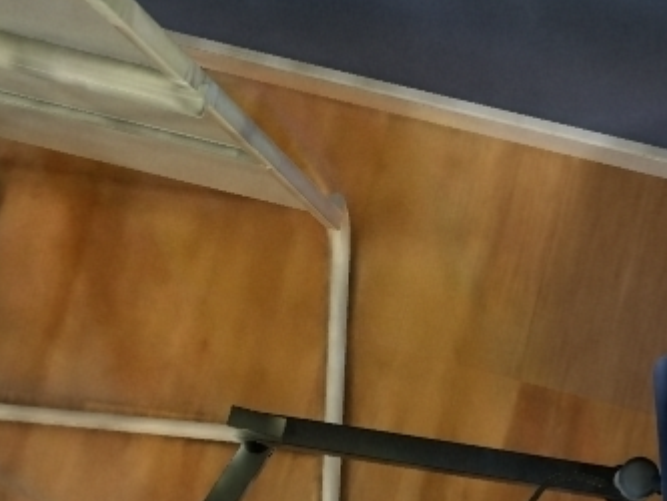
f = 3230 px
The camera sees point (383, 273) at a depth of 3.33 meters.
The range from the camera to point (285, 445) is 2.23 meters.
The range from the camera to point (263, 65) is 3.30 meters.
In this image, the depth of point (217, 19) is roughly 3.20 meters.
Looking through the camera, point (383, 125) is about 3.36 meters away.
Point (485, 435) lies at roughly 3.29 meters from the camera.
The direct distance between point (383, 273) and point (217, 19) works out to 0.33 meters.
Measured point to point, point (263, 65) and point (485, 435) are 0.44 meters apart.
